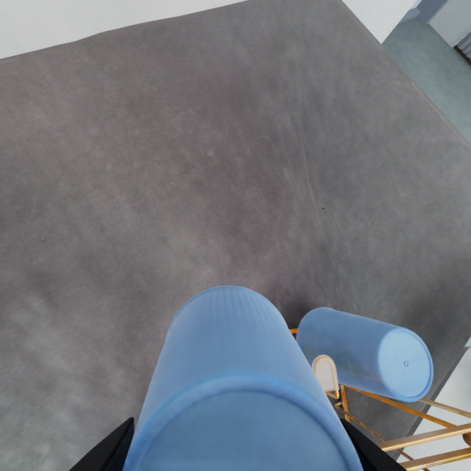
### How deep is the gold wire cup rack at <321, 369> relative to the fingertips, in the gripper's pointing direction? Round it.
11 centimeters

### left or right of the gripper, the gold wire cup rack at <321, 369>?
right

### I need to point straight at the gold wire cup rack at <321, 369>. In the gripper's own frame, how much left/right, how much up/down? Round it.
right 7 centimeters and down 5 centimeters

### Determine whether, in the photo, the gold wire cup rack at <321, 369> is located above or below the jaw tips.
above

